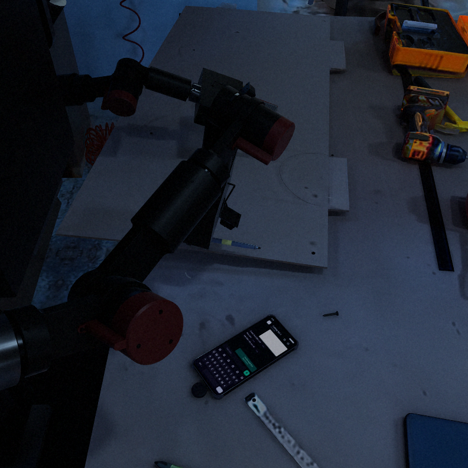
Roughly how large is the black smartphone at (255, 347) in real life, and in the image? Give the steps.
Actual size ~ 16.0 cm
Opposite edges: (203, 382), (285, 328)
Apparent size = sqrt((285 - 203)**2 + (382 - 328)**2) = 98 px
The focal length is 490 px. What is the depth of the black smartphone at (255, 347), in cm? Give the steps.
Depth = focal length * actual size / apparent size = 490 * 16.0 / 98 = 80.0 cm
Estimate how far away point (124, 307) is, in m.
0.443
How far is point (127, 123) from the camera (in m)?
1.140
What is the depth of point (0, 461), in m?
1.037
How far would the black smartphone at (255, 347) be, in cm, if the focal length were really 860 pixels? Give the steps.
Depth = focal length * actual size / apparent size = 860 * 16.0 / 98 = 140.4 cm
